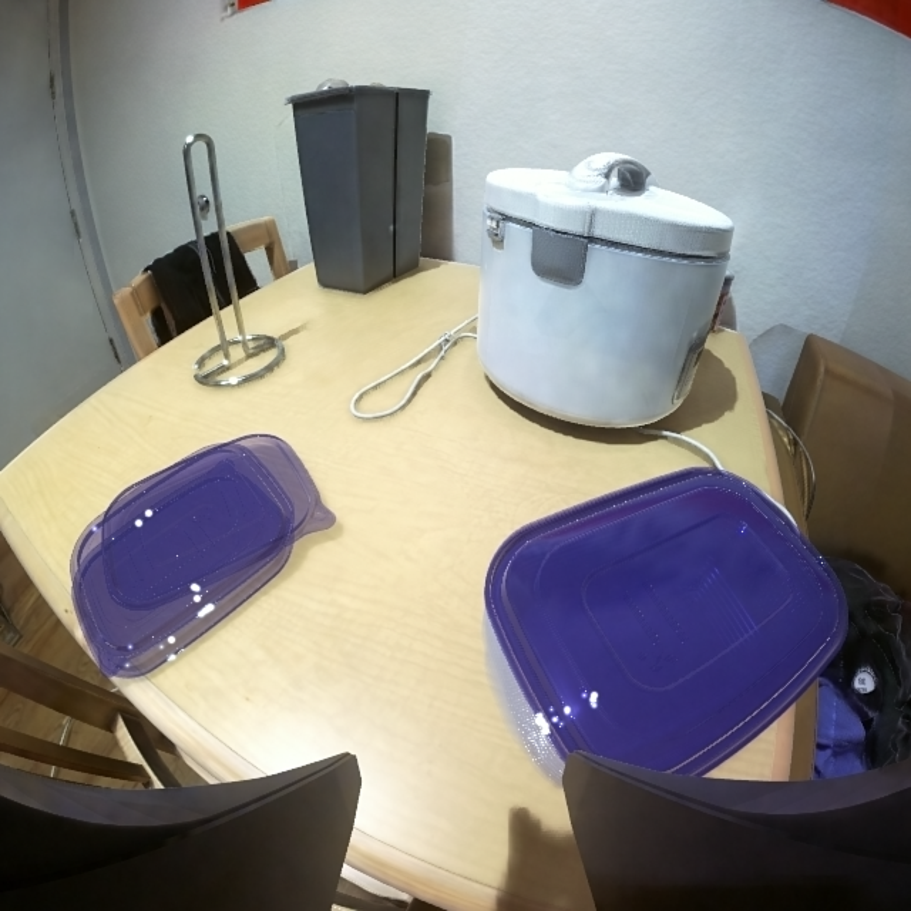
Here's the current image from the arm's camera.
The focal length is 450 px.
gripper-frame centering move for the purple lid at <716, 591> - Right 13.3 cm, then down 2.6 cm.
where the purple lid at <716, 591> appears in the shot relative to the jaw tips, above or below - Above.
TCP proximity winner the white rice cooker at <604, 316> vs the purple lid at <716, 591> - The purple lid.
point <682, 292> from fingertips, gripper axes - Right 19.2 cm, then up 14.6 cm, then forward 29.1 cm.
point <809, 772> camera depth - 24.3 cm.
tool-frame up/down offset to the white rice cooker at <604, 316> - Up 12.0 cm.
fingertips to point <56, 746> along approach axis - 9.6 cm.
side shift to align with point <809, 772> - Right 31.7 cm.
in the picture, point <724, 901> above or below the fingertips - Below.
